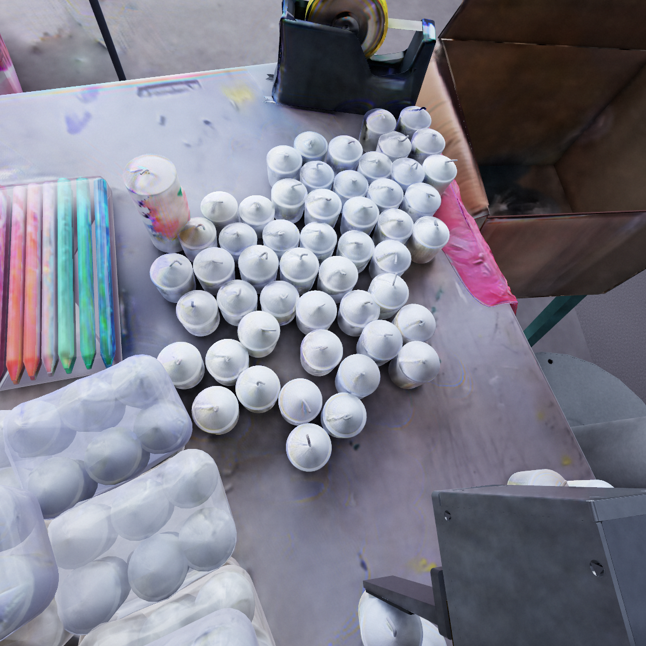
**Question:** Which one is less deep in the scene, the white candle at (178, 275) or the wrapped pack at (88, 451)?
**Answer:** That's the wrapped pack.

**Question:** Less than 32 cm from the camera: is that where point (272, 179) is?
**Answer:** no

**Question:** Is the distance from the camera to point (166, 90) greater than the distance to point (539, 622)?
**Answer:** yes

**Question:** I need to know which is nearer the camera, point (245, 185) or point (642, 352).
**Answer:** Point (245, 185) is in front.

**Question:** depth of point (296, 128)
**Answer:** It's roughly 50.3 cm from the lens.

**Question:** Can you tell how far point (213, 41) is from the camera?
**Answer:** Roughly 158.9 cm from the viewpoint.

